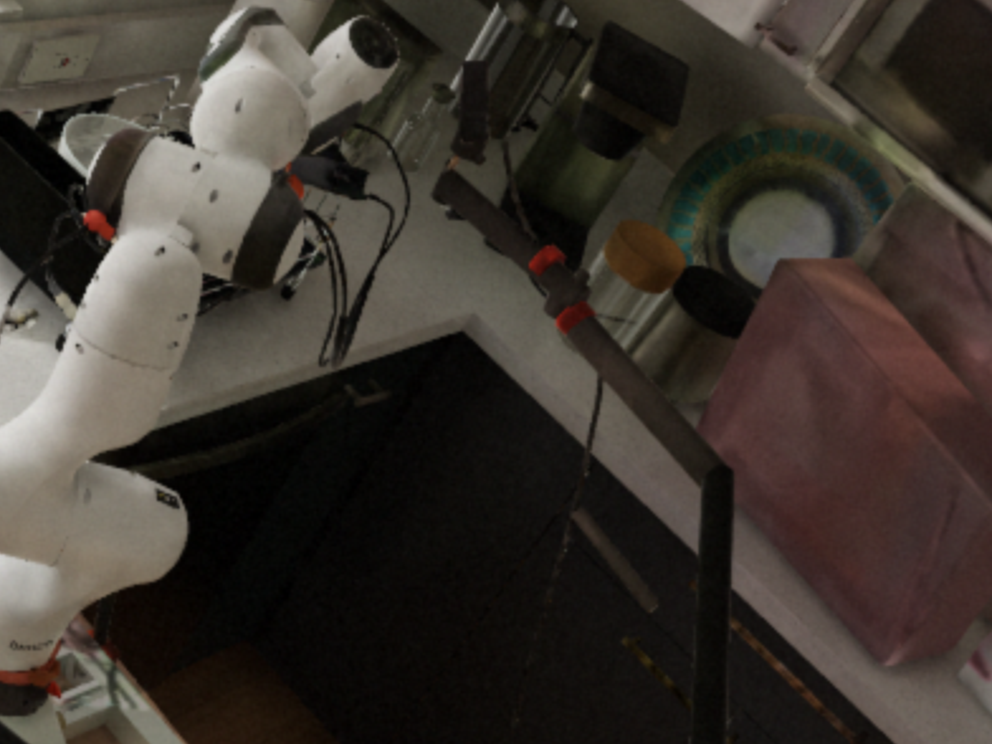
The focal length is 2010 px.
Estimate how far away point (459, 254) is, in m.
3.176
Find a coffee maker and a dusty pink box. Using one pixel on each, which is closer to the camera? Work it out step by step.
Coffee maker: at (593, 140), depth ≈ 313.7 cm
Dusty pink box: at (935, 525), depth ≈ 274.3 cm
Depths: 274.3 < 313.7
Closer to the camera: dusty pink box
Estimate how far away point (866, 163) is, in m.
3.247
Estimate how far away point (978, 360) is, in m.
2.973
